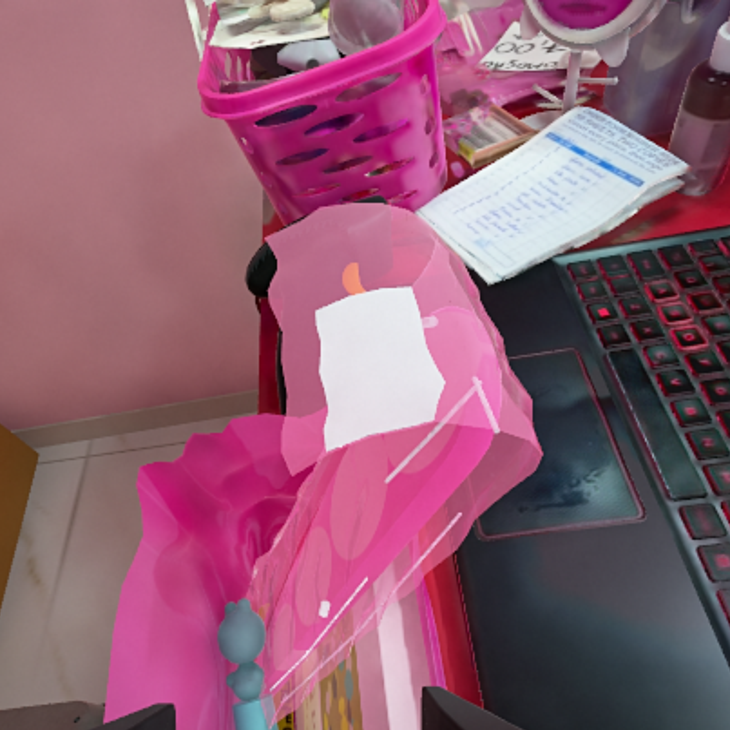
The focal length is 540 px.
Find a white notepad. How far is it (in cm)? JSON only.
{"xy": [542, 203], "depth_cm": 37.9}
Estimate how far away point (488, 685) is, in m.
0.221
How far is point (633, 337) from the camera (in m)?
0.310
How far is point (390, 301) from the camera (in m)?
0.098
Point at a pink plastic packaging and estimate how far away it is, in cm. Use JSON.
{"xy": [393, 365], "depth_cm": 8.6}
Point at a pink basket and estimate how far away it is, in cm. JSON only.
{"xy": [424, 24], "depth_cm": 30.9}
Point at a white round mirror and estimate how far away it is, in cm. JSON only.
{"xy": [596, 19], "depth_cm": 35.0}
